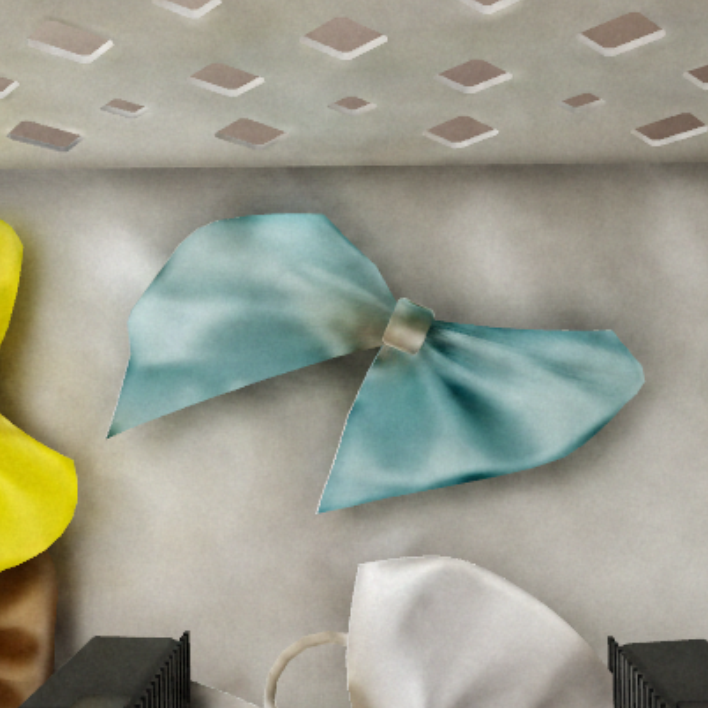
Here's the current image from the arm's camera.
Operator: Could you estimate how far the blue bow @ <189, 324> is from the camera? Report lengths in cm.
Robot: That's 9.8 cm.
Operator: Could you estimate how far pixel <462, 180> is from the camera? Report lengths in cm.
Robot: That's 10.4 cm.
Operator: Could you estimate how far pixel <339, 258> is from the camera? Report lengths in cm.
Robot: That's 9.9 cm.
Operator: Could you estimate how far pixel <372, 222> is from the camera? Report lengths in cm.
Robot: That's 10.5 cm.
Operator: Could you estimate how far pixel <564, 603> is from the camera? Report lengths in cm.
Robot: That's 10.4 cm.
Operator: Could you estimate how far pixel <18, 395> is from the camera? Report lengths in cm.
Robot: That's 10.7 cm.
